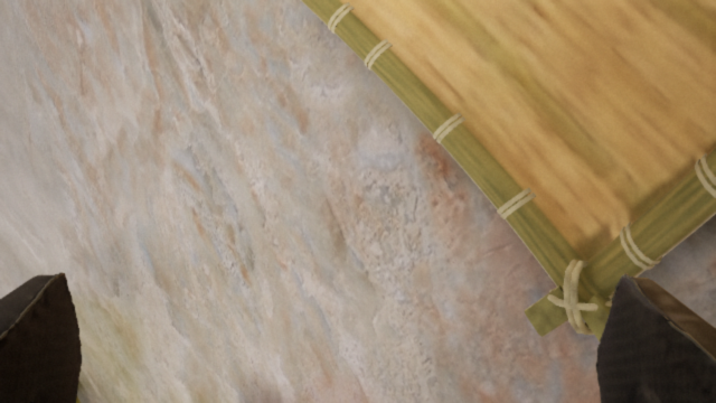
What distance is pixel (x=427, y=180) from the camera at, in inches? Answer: roughly 9.2 in
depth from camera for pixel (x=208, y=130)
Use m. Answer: roughly 0.315 m
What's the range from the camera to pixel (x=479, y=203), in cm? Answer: roughly 22.1 cm
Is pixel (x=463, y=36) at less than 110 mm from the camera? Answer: no
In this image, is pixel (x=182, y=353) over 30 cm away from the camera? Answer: yes
